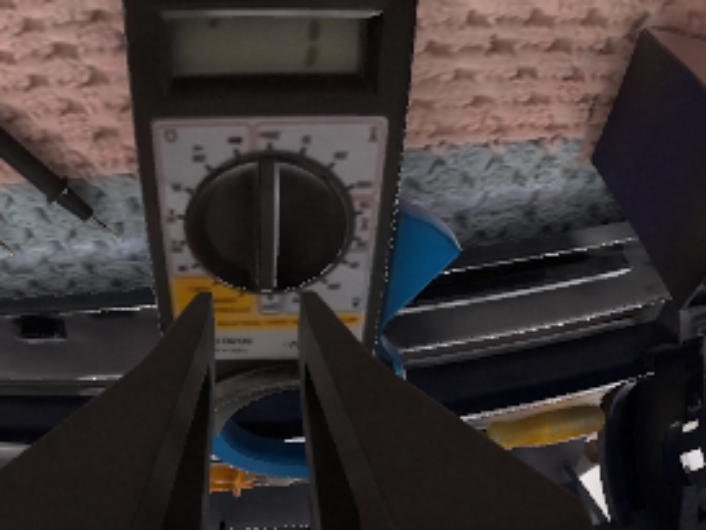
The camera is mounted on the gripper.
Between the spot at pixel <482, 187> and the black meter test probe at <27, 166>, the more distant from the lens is the spot at pixel <482, 187>.
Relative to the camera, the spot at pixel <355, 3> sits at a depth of 11.0 centimeters.
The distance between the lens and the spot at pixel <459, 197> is 20.5 centimeters.
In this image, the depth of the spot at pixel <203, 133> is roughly 12.3 centimeters.
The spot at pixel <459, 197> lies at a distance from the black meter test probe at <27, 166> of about 14.9 centimeters.
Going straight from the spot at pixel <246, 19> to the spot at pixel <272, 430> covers 20.3 centimeters.
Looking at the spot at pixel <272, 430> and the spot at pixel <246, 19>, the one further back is the spot at pixel <272, 430>.
